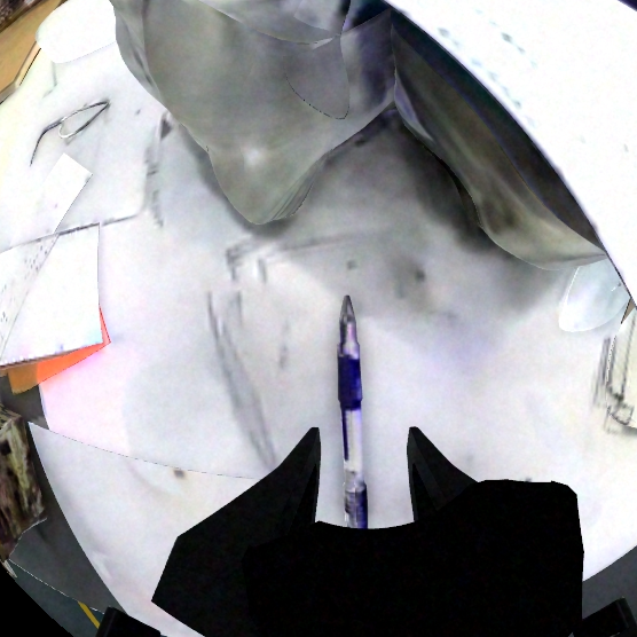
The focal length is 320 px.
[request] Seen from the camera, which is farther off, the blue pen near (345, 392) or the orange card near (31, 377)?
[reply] the orange card
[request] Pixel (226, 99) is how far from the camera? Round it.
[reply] approx. 7 cm
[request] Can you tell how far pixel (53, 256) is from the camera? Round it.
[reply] approx. 18 cm
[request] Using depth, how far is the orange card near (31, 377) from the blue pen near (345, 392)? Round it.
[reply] approx. 25 cm
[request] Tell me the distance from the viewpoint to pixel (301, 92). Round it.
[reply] approx. 7 cm
